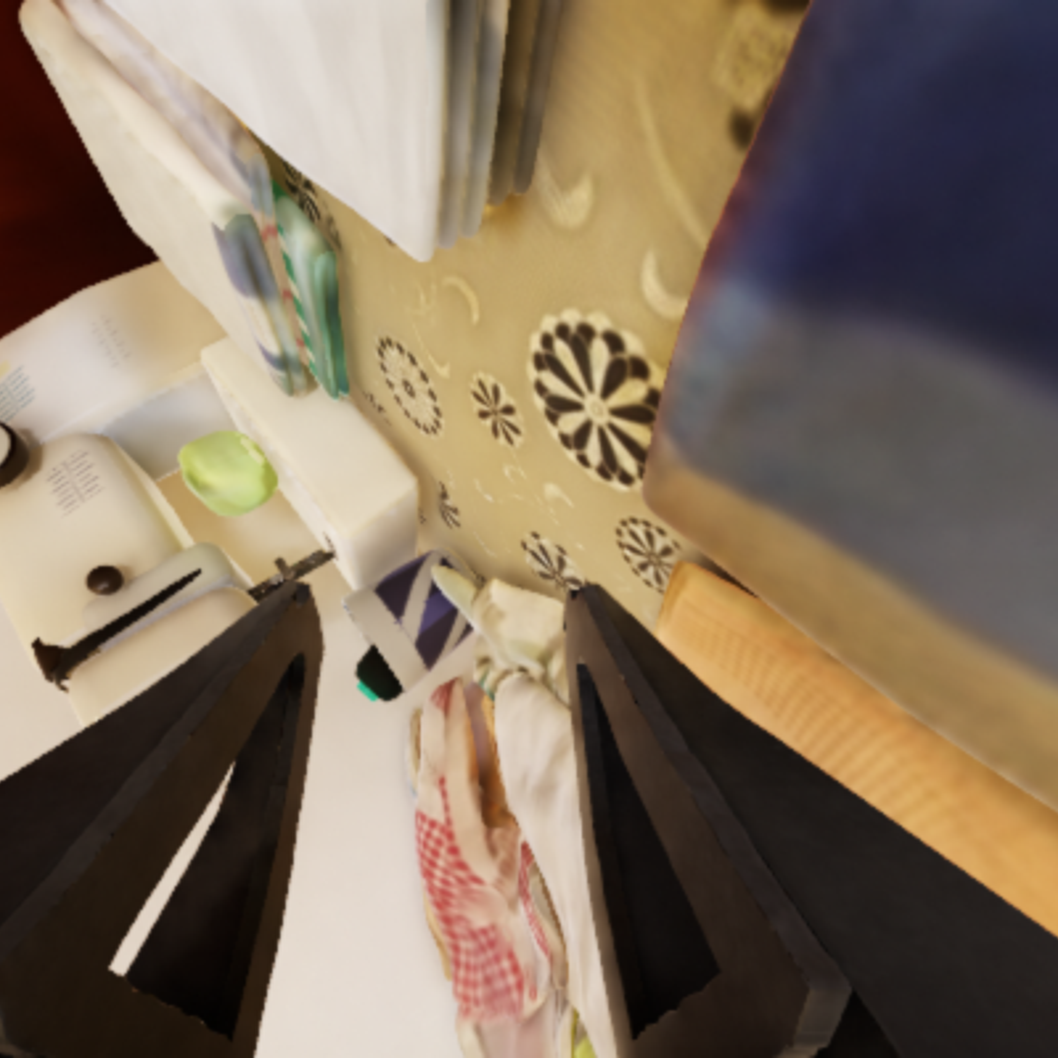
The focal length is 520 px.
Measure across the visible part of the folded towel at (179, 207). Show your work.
Real span: about 25.2 cm
Endpoints: (21, 28), (296, 339)
Span in pixels = sqrt((296 - 21)^2 + (339 - 28)^2) = 415 px
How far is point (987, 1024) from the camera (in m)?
0.030
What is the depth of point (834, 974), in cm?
3.2
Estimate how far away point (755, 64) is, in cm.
10.0
